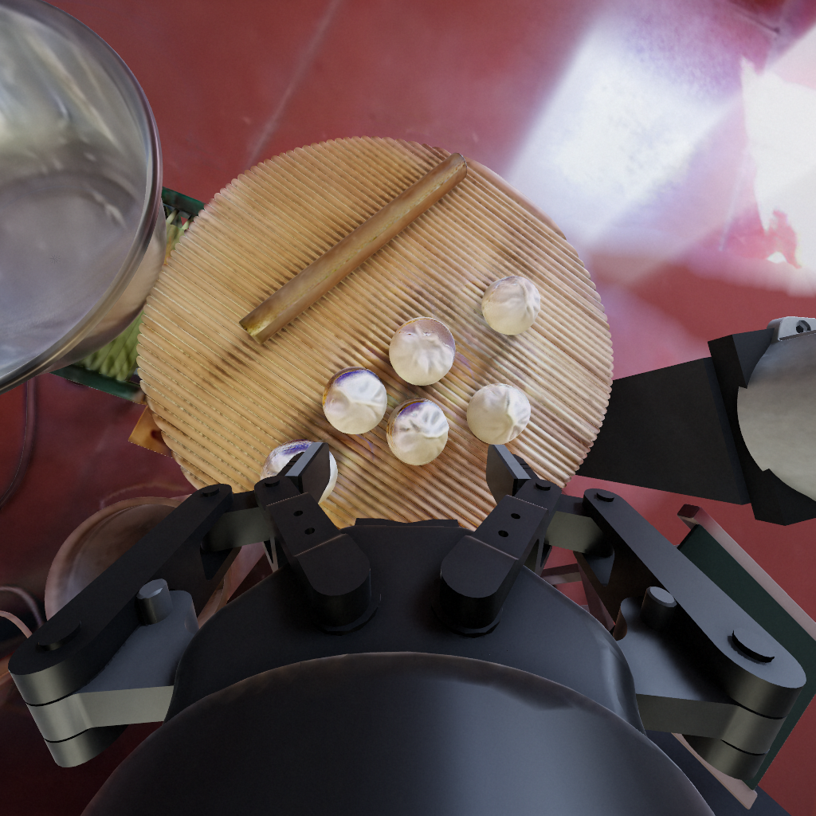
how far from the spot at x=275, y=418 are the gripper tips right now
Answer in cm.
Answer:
18.5 cm
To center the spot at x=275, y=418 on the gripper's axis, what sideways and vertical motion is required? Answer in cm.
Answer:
13.1 cm left / 2.1 cm down
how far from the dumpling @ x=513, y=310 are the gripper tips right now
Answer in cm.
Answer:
21.2 cm
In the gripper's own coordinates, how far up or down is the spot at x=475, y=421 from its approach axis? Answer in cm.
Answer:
2.2 cm down
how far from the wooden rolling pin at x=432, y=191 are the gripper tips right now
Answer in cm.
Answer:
30.7 cm
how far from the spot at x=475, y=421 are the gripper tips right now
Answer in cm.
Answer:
14.4 cm
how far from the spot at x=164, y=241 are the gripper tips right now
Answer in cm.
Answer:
33.4 cm
